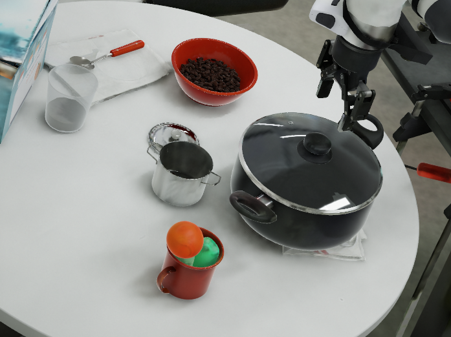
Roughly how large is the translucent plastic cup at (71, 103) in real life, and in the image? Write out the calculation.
Actual size ≈ 11.7 cm
Opposite edges: (69, 132), (74, 64)
Size in pixels = √((74 − 69)² + (132 − 64)²) = 68 px
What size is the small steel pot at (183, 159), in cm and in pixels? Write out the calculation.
Actual size ≈ 11.1 cm
Opposite edges: (180, 140), (190, 205)
Size in pixels = √((190 − 180)² + (205 − 140)²) = 66 px
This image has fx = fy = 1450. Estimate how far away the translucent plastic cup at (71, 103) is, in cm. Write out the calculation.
Distance from the camera = focal length × actual size ÷ size in pixels = 1450 × 11.7 ÷ 68 = 249.5 cm
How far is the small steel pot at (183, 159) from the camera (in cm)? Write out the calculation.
Distance from the camera = focal length × actual size ÷ size in pixels = 1450 × 11.1 ÷ 66 = 243.9 cm
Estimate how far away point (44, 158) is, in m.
2.421
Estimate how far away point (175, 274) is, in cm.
222.8
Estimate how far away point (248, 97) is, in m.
2.685
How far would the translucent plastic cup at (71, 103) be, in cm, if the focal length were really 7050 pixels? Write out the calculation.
Distance from the camera = focal length × actual size ÷ size in pixels = 7050 × 11.7 ÷ 68 = 1213.0 cm
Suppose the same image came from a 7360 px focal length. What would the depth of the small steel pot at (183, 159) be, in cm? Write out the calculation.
Distance from the camera = focal length × actual size ÷ size in pixels = 7360 × 11.1 ÷ 66 = 1237.8 cm
